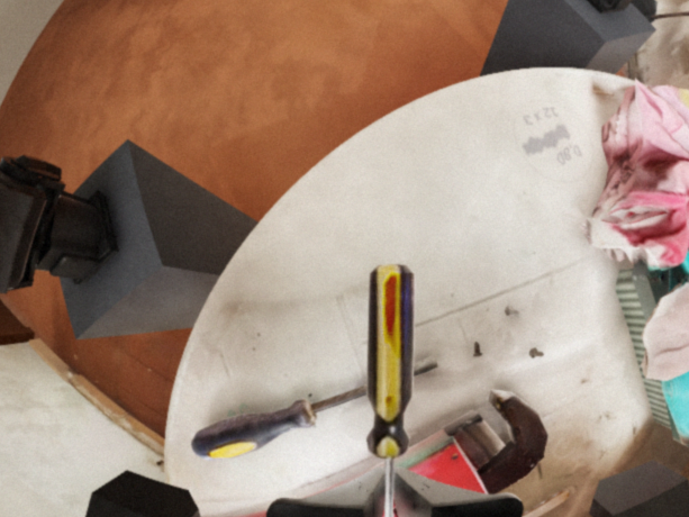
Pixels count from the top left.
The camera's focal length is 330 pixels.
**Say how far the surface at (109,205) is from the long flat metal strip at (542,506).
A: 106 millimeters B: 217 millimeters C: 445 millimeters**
C

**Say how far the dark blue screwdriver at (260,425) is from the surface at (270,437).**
11 millimeters

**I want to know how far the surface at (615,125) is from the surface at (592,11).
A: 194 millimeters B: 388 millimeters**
A

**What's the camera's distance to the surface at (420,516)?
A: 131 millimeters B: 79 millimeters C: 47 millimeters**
B

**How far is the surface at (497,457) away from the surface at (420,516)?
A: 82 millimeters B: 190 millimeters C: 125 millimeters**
C

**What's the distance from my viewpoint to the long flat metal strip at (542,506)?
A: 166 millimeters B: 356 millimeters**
A

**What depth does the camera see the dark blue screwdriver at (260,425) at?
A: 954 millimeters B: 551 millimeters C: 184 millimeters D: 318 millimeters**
C

